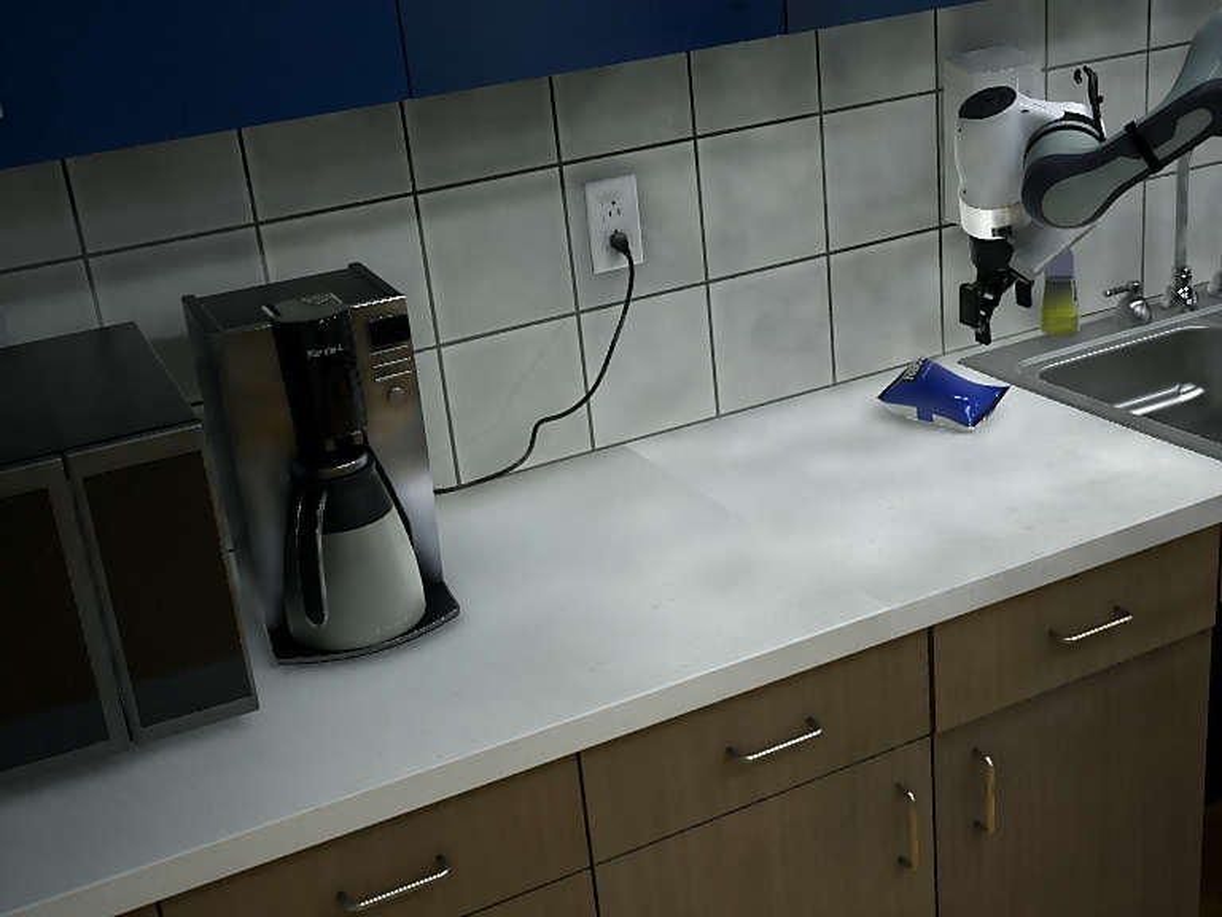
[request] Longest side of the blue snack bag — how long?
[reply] roughly 0.14 m
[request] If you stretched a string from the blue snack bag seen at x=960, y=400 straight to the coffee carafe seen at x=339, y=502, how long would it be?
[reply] roughly 0.90 m
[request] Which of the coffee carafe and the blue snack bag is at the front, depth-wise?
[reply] the coffee carafe
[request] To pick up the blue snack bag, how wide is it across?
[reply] roughly 0.08 m
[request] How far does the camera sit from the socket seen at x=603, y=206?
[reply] roughly 2.05 m
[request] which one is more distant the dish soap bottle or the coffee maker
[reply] the dish soap bottle
